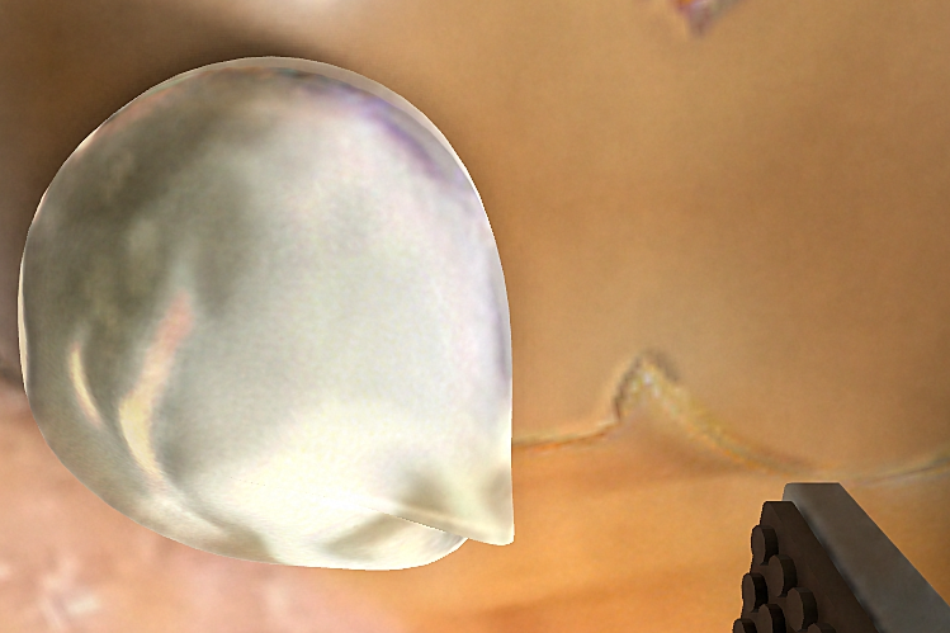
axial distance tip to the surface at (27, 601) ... 5 cm
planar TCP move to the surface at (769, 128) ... right by 6 cm, up by 2 cm
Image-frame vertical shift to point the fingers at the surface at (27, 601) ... down
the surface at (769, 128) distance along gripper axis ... 5 cm
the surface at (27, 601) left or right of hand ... left
